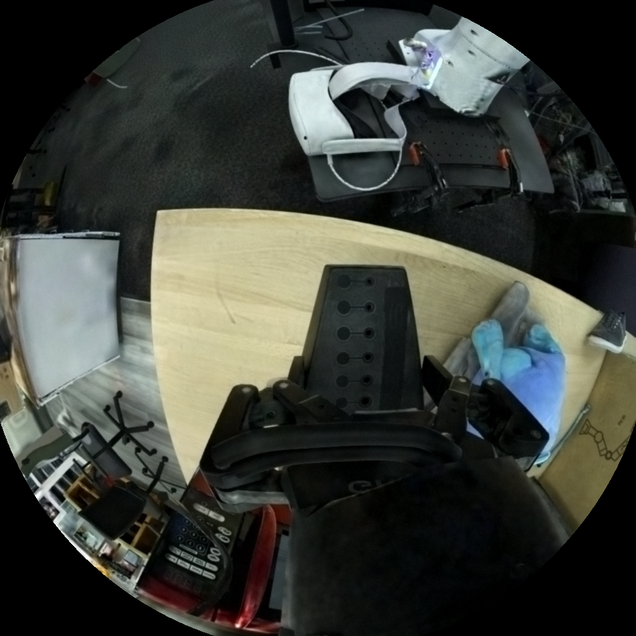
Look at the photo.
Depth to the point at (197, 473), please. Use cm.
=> The depth is 27.7 cm.
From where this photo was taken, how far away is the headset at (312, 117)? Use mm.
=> Its depth is about 227 mm.
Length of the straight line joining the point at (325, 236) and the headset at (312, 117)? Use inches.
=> 7.1 in
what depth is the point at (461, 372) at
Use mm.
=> Depth: 254 mm.
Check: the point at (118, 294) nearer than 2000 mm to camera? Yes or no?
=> Yes
